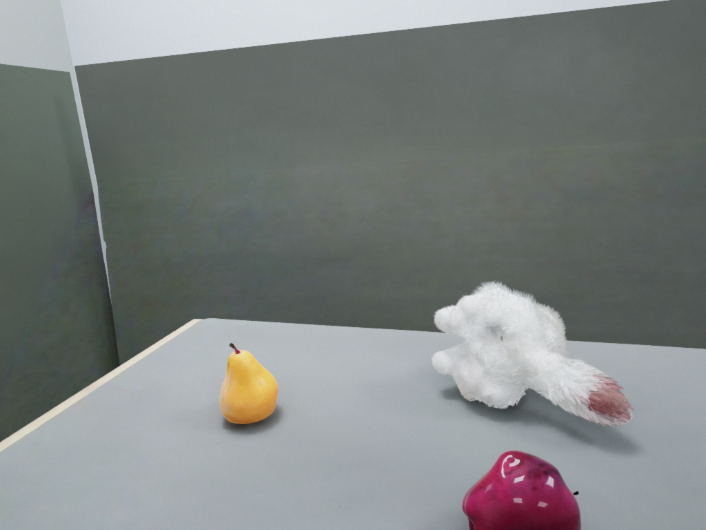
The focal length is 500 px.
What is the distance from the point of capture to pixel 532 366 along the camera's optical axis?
0.56 metres

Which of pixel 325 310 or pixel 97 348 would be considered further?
pixel 97 348

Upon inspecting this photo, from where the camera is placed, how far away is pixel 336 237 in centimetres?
101.2

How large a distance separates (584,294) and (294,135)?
0.62 metres

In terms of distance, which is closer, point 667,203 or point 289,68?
point 667,203

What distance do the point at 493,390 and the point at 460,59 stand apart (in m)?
0.58

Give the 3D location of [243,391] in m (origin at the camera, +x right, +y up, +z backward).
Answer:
(-0.128, -0.148, -0.583)

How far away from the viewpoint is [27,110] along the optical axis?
1.02m

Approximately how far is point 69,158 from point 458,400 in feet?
3.30

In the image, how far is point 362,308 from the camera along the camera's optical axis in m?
1.04

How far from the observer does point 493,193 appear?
36.09 inches

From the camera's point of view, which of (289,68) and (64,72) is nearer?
(289,68)

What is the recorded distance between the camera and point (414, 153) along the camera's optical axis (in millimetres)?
931

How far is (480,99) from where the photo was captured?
0.88 meters

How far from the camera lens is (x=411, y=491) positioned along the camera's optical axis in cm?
47.9

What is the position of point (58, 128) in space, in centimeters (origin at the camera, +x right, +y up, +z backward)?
(-64.6, 29.9, -109.8)

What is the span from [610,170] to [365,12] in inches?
36.18
